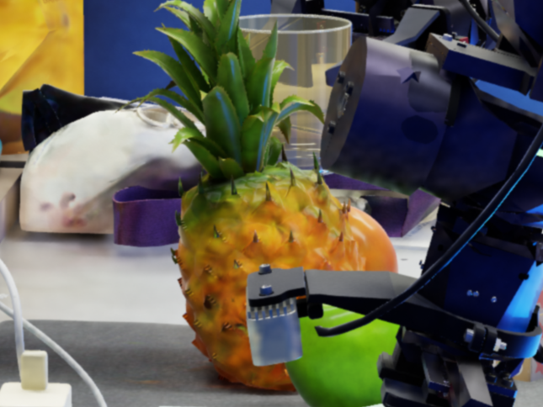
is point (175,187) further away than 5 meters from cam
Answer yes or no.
No
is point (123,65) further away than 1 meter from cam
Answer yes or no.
Yes
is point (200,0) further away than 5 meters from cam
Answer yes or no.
No
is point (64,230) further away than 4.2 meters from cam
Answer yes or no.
No
